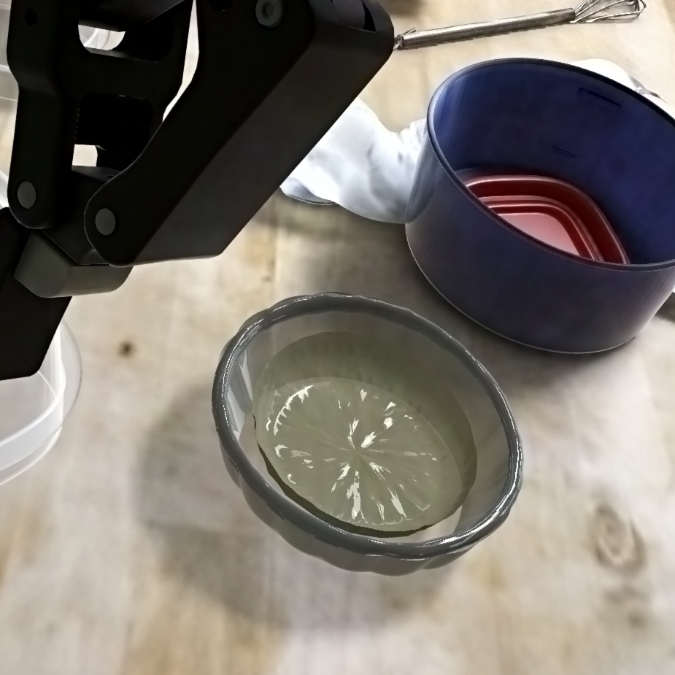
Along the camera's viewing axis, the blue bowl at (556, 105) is 0.48m out.
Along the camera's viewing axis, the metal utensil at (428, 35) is 0.57m out.
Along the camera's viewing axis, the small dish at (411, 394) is 0.39m out.
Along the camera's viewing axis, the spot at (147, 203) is 0.21m out.
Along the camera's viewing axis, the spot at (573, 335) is 0.43m out.
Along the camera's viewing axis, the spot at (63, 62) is 0.22m out.
